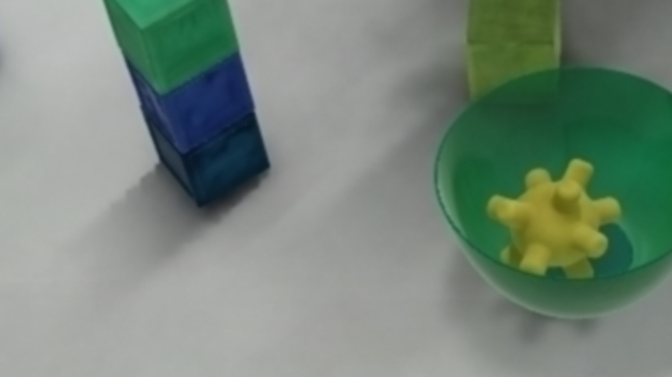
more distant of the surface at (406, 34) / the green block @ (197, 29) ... the surface at (406, 34)
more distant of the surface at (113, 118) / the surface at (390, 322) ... the surface at (113, 118)
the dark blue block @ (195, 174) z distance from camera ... 91.4 centimeters
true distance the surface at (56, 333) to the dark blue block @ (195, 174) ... 12.9 centimeters
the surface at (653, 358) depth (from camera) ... 82.6 centimeters
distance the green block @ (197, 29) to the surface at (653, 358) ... 31.2 centimeters
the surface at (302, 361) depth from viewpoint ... 85.6 centimeters
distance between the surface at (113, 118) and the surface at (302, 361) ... 24.2 centimeters
